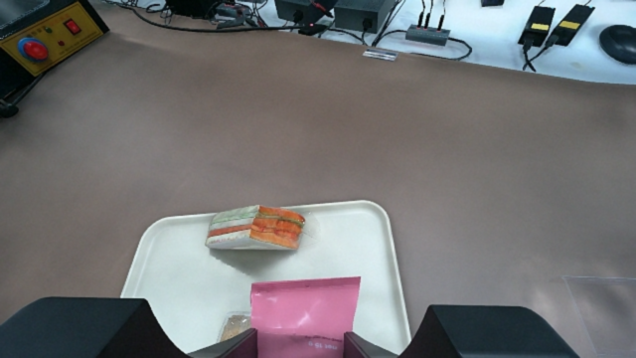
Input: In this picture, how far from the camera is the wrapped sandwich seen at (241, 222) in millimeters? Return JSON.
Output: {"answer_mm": 316}
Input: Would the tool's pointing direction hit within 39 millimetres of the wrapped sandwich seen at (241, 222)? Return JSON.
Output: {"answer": false}
